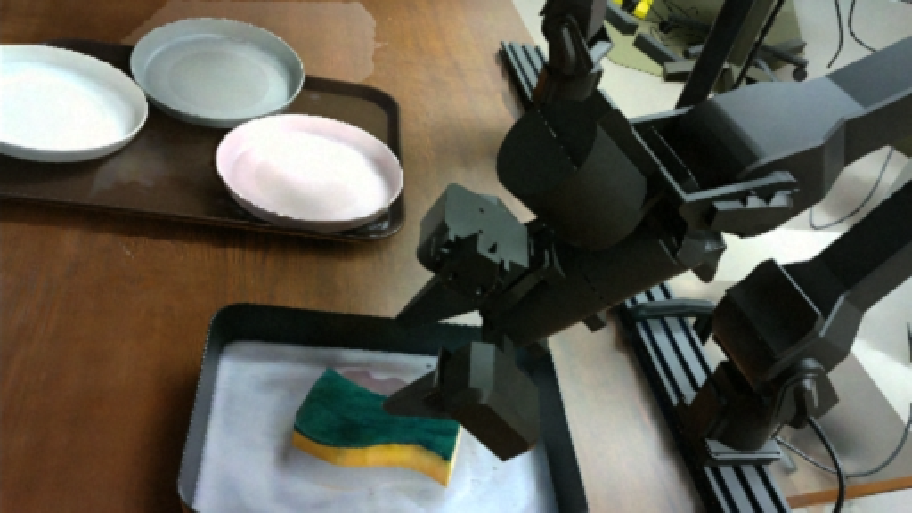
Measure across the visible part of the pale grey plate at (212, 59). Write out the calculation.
Physical size ≈ 18.4 cm
Edges: (131, 73), (302, 73)
Size in pixels = 302 - 131 = 171 px
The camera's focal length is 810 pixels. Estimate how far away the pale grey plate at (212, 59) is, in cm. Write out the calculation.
Distance from the camera = focal length × physical size / size in pixels = 810 × 18.4 / 171 = 87.2 cm
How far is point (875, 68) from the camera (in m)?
0.435
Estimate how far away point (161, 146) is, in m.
0.812
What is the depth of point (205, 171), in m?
0.797
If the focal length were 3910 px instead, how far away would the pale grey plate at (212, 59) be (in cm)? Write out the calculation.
Distance from the camera = focal length × physical size / size in pixels = 3910 × 18.4 / 171 = 420.7 cm
